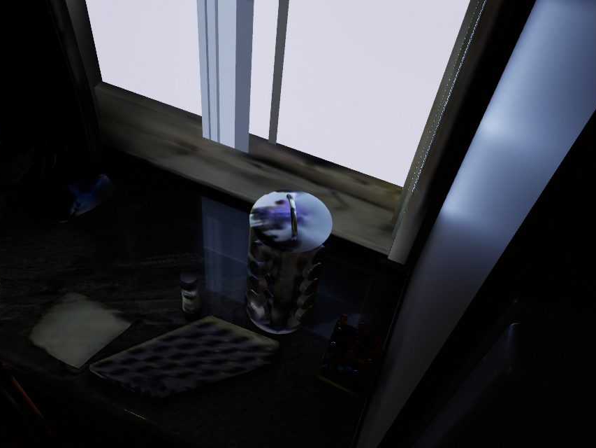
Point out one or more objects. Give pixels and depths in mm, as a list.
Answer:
- white napkin [76, 320]: 1356 mm
- small bottle [192, 280]: 1300 mm
- dark checkered mat [234, 358]: 1314 mm

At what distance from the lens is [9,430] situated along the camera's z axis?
2051mm

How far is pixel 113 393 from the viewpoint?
49.40 inches

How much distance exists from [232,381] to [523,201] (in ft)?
3.313

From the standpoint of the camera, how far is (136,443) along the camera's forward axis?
1.539 meters

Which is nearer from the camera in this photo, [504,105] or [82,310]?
[504,105]

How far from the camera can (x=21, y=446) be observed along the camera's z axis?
2.020 meters

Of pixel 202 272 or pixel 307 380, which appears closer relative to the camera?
pixel 307 380

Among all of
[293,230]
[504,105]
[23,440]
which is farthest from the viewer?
[23,440]

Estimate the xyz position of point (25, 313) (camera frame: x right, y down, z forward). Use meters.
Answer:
(-0.669, 0.219, 1.359)

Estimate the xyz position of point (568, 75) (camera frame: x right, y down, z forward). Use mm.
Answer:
(216, -118, 438)

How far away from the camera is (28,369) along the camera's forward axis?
4.185 ft

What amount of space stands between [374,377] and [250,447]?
32.9 cm

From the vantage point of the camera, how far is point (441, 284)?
761mm

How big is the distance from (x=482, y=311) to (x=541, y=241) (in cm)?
10.8

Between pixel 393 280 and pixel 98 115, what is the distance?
102.9 centimetres

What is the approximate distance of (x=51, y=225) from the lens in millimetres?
1534

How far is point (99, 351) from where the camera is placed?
4.313 feet
